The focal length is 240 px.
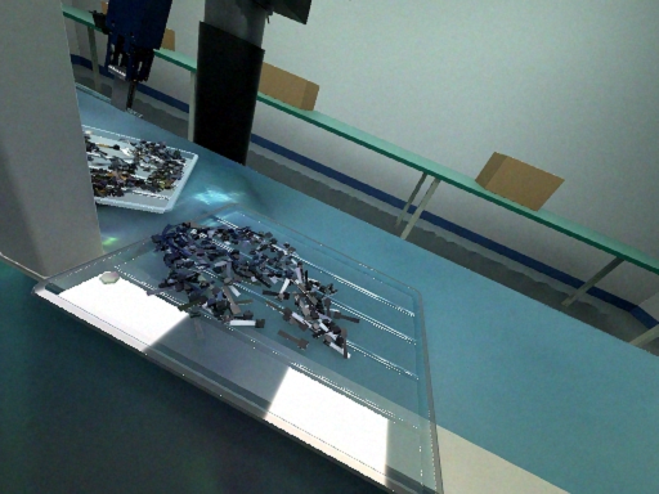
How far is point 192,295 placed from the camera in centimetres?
20.8

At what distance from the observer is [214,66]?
60.0 cm

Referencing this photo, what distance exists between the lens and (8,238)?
177 mm

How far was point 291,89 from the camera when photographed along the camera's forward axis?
193.6cm

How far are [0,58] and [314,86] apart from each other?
7.554ft

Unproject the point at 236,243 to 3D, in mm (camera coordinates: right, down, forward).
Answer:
(-114, -4, 297)

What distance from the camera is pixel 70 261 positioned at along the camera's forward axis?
0.199 meters

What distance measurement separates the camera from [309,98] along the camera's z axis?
2060mm

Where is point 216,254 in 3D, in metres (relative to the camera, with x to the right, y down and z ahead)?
(-0.122, 0.008, 0.265)

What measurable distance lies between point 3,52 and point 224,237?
194 mm

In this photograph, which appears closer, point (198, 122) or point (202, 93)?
point (202, 93)

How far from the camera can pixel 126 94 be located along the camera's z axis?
417mm

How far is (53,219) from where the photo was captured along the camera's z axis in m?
0.175

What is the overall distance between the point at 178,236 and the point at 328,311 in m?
0.182

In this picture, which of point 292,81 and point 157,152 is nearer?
point 157,152

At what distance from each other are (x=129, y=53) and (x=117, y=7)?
0.169ft

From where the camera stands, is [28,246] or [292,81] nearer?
[28,246]
